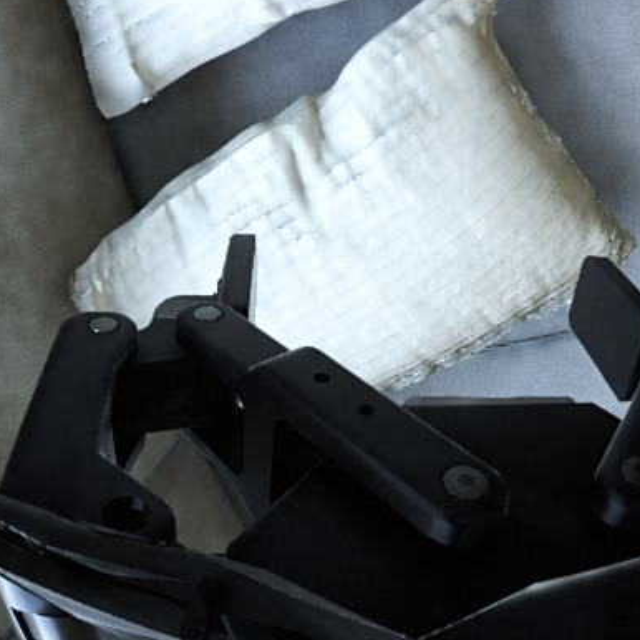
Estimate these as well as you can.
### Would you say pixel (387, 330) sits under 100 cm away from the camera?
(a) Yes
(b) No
(a) Yes

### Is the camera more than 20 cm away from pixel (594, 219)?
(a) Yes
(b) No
(a) Yes

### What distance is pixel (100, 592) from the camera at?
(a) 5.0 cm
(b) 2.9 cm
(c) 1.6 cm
(a) 5.0 cm

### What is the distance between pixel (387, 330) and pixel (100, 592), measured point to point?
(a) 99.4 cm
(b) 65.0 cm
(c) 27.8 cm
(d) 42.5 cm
(d) 42.5 cm

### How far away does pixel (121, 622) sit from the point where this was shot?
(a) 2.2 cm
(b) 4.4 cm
(b) 4.4 cm

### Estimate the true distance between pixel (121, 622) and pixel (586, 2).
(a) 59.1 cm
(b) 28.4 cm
(a) 59.1 cm

